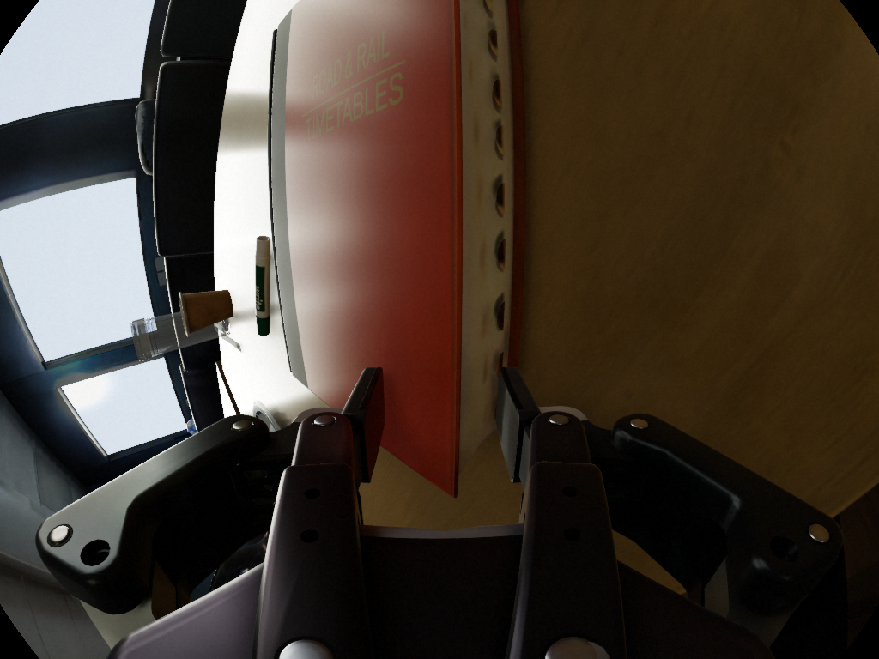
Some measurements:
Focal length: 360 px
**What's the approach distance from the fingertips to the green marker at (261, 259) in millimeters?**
228 mm

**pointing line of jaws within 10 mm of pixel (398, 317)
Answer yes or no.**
No

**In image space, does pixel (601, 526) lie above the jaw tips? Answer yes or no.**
No

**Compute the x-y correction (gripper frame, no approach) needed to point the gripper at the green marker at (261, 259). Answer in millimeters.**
185 mm left and 38 mm up

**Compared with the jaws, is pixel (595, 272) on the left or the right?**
Right

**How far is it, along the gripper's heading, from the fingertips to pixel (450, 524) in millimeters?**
68 mm

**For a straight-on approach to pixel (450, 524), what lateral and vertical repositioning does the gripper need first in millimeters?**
7 mm right and 136 mm down

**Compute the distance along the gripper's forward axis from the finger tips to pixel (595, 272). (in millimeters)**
5 mm

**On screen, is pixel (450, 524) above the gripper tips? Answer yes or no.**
No

